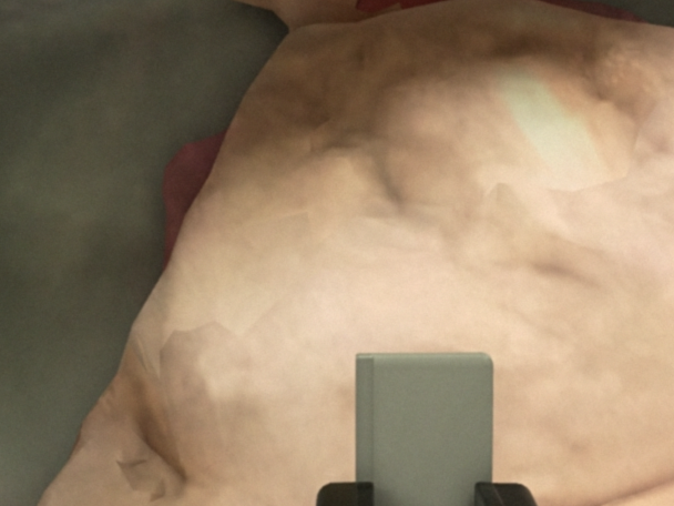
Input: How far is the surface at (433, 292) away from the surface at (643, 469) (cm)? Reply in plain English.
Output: Around 4.3 cm, point to point.
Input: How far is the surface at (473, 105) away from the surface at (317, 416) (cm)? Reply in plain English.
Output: Around 6.0 cm, point to point.
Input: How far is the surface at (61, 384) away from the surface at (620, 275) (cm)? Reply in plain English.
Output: Around 12.1 cm, point to point.
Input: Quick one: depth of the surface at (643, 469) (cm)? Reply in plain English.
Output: 20.8 cm.
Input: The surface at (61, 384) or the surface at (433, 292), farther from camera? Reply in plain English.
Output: The surface at (61, 384), it's more distant.
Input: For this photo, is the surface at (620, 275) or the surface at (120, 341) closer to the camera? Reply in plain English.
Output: The closer one is the surface at (620, 275).
